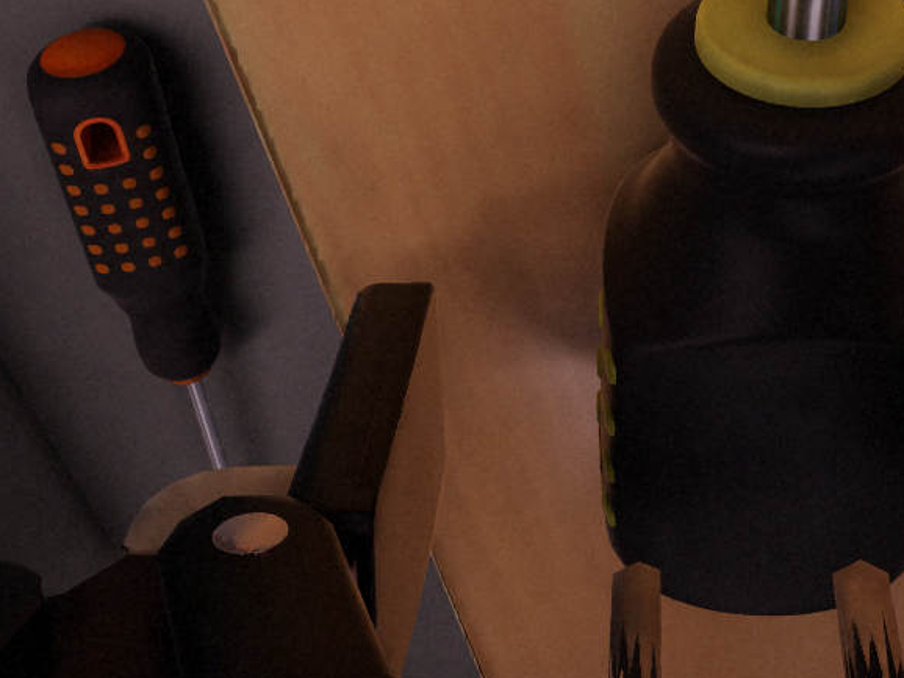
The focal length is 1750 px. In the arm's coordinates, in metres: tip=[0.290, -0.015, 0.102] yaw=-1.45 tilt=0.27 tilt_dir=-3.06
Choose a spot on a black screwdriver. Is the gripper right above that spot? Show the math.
Black screwdriver: pixel (127, 249)
Where the gripper would land: (705, 295)
Offset right in the picture ≈ -0.133 m
Offset up in the picture ≈ -0.163 m (measured parallel to the ground, though from here the point appears above the landing spot)
Picture right, in the arm's axes = (cos(yaw), sin(yaw)) = (cos(-1.45), sin(-1.45)) = (0.121, -0.993)
Picture up, in the arm's axes = (-sin(yaw), cos(yaw)) = (0.993, 0.121)
Move = offset right · picture right + offset up · picture up = -0.133 · (0.121, -0.993) + (-0.163) · (0.993, 0.121) = (-0.178, 0.112) m
New position = tip + move = (0.290, -0.015) + (-0.178, 0.112) = (0.112, 0.097) m
Length of the move = √((-0.178)² + 0.112²) = 0.210 m
Lined up (within 0.02 m)? 0.210 ≥ 0.02, so no
